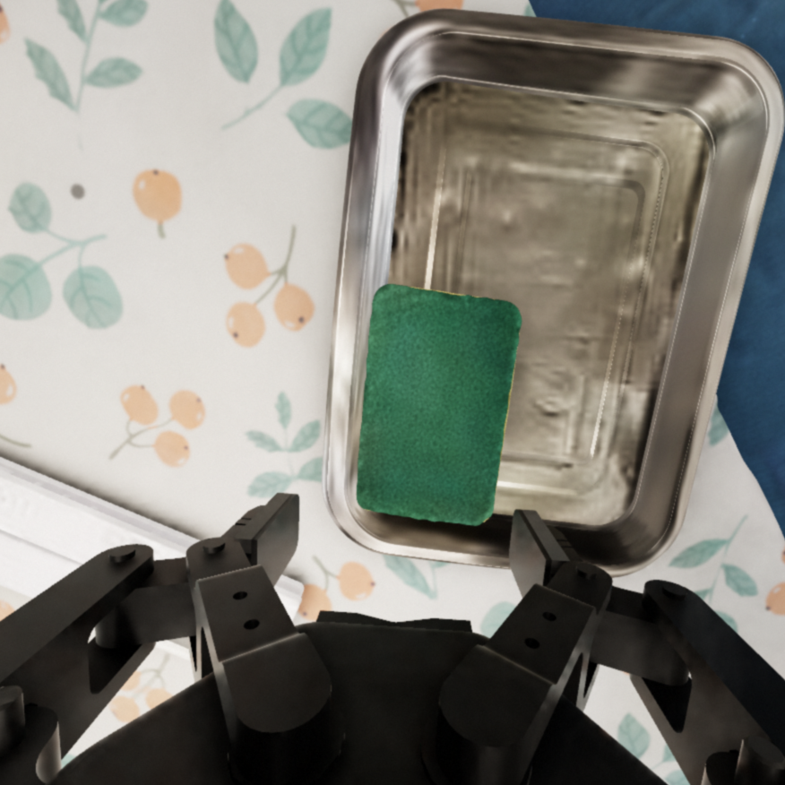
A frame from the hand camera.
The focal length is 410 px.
gripper to the green sponge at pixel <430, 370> move?? left right up down fwd back
(Unit: m)
0.01 meters right, then 0.05 meters up, then 0.04 meters forward.
To line the tool tip up with the spot at pixel <410, 336>, do you move up or down in the image?
Up.
The spot at pixel <372, 497> — depth? (Unit: m)
0.20 meters.
Along the approach vector, what's the offset from the TCP to the spot at pixel <450, 504>? (Unit: m)
0.04 meters.
How deep is the spot at pixel <410, 336> relative to the fingertips, in the gripper's pointing direction? (Unit: m)
0.04 meters.
Lateral offset, tool tip to the spot at pixel <450, 504>? (Unit: m)
0.02 meters right.
